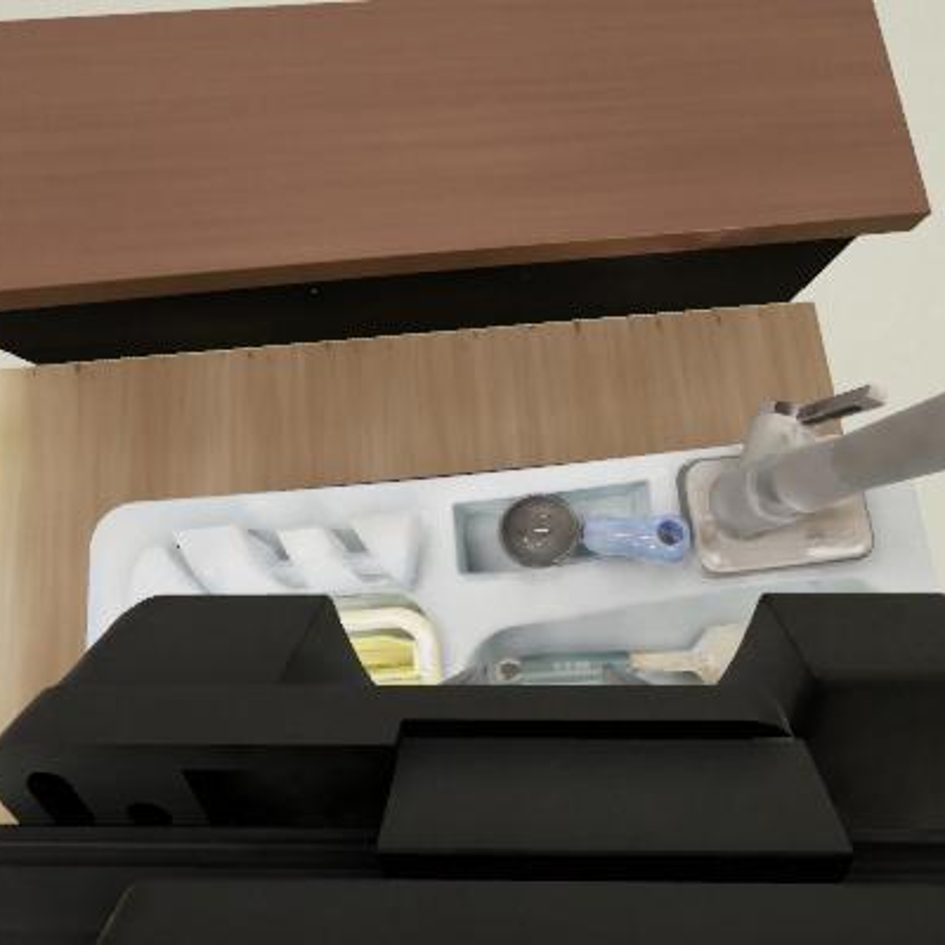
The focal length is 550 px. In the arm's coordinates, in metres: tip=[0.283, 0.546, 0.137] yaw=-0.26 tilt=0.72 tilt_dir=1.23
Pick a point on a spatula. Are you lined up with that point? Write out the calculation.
Spatula: pixel (709, 660)
Where the gripper would land if lowered vertically: (524, 628)
Error right in the picture ≈ 0.101 m
Error up in the picture ≈ -0.017 m
Picture right, in the arm's axes = (cos(yaw), sin(yaw)) = (cos(-0.26), sin(-0.26)) = (0.966, -0.257)
Picture up, in the arm's axes = (-sin(yaw), cos(yaw)) = (0.257, 0.966)
Move = error right × picture right + error up × picture up = 0.101 × (0.966, -0.257) + (-0.017) × (0.257, 0.966) = (0.093, -0.042) m
Target = tip + move = (0.283, 0.546) + (0.093, -0.042) = (0.376, 0.504) m
Distance to move = √(0.093² + (-0.042)²) = 0.102 m
Lined up (within 0.02 m)? 0.102 ≥ 0.02, so no
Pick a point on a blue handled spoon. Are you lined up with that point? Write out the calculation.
Blue handled spoon: pixel (539, 539)
Where the gripper would land if lowered vertically: (524, 628)
Error right in the picture ≈ 0.005 m
Error up in the picture ≈ 0.046 m
Picture right, in the arm's axes = (cos(yaw), sin(yaw)) = (cos(-0.26), sin(-0.26)) = (0.966, -0.257)
Picture up, in the arm's axes = (-sin(yaw), cos(yaw)) = (0.257, 0.966)
Move = error right × picture right + error up × picture up = 0.005 × (0.966, -0.257) + 0.046 × (0.257, 0.966) = (0.017, 0.043) m
Target = tip + move = (0.283, 0.546) + (0.017, 0.043) = (0.300, 0.589) m
Distance to move = √(0.017² + 0.043²) = 0.046 m
Lined up (within 0.02 m)? 0.046 ≥ 0.02, so no
